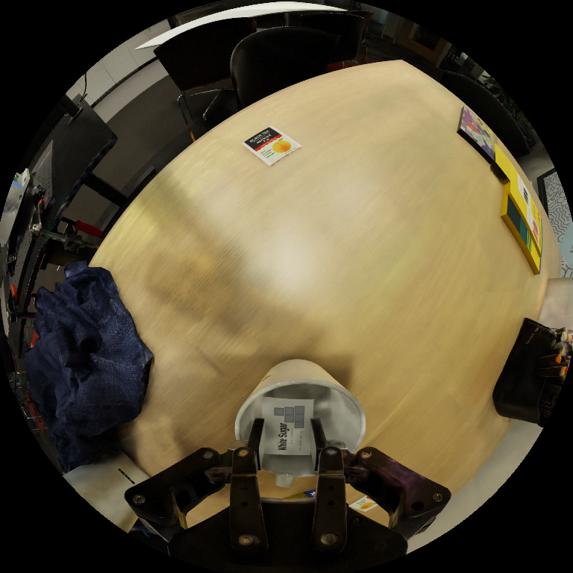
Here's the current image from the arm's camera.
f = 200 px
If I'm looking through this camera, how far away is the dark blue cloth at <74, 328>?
Approximately 159 mm.
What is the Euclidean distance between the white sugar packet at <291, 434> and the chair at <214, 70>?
It's about 1265 mm.
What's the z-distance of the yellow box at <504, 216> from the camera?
It's 209 mm away.
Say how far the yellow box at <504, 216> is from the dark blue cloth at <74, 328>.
Around 737 mm.
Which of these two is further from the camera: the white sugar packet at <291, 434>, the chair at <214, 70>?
The chair is more distant.
